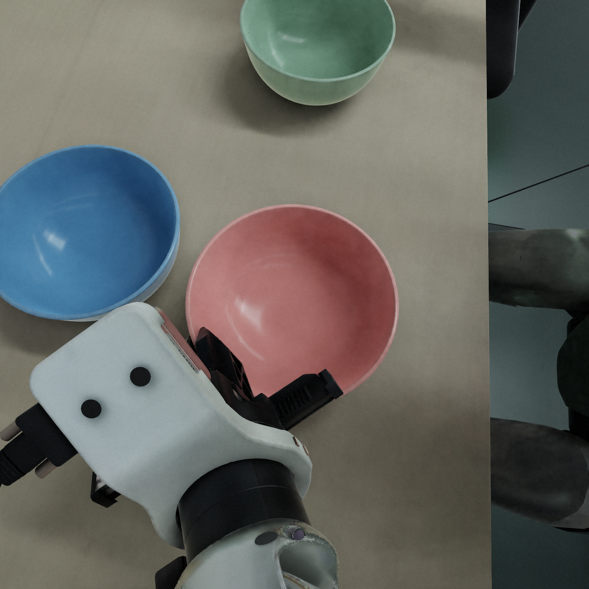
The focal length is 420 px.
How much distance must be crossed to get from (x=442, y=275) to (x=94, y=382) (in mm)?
284

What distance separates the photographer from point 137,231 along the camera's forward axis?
34.1 centimetres

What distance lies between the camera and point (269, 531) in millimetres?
133

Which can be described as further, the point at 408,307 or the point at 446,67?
the point at 446,67

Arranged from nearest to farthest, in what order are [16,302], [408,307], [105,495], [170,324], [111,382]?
[111,382] → [170,324] → [105,495] → [16,302] → [408,307]

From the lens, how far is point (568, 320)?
3.806 feet

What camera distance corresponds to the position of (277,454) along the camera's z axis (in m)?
0.165

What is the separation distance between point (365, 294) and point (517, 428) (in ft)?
0.926

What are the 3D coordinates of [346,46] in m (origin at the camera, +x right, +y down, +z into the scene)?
(0.051, -0.242, 0.410)

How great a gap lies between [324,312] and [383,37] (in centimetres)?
25.7

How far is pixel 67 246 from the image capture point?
1.094ft

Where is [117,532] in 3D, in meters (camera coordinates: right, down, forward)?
(-0.117, 0.157, 0.277)

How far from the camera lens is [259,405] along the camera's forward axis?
0.189 meters

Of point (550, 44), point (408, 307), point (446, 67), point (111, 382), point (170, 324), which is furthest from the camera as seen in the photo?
point (550, 44)

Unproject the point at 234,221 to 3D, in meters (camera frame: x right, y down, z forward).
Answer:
(-0.040, -0.048, 0.278)

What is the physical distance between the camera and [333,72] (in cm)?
40.7

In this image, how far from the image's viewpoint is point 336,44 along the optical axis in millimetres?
413

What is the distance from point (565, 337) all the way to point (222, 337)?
1163 mm

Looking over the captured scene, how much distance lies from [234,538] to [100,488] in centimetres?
8.6

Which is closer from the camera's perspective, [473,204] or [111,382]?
[111,382]

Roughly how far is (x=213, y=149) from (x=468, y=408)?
0.991ft

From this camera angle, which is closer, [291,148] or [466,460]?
[466,460]

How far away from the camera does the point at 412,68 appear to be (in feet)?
1.378
